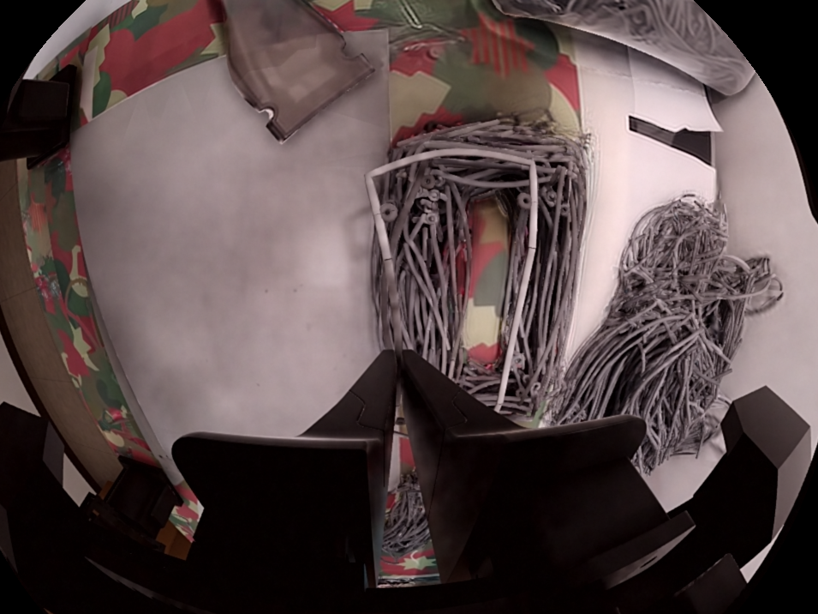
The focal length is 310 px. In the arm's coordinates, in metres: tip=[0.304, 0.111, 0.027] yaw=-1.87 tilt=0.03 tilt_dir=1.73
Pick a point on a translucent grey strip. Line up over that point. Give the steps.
Translucent grey strip: at (283, 58)
Where the gripper would land: (392, 314)
Error right in the picture ≈ -0.052 m
Error up in the picture ≈ 0.126 m
Picture right, in the arm's axes = (cos(yaw), sin(yaw)) = (cos(-1.87), sin(-1.87)) = (-0.295, -0.956)
Picture up, in the arm's axes = (-sin(yaw), cos(yaw)) = (0.956, -0.295)
Move = error right * picture right + error up * picture up = -0.052 * (-0.295, -0.956) + 0.126 * (0.956, -0.295) = (0.136, 0.013) m
Target = tip + move = (0.304, 0.111) + (0.136, 0.013) = (0.440, 0.124) m
Distance to move = sqrt(0.136^2 + 0.013^2) = 0.137 m
Lined up to begin with (within 0.02 m)? 0.137 >= 0.02, so no
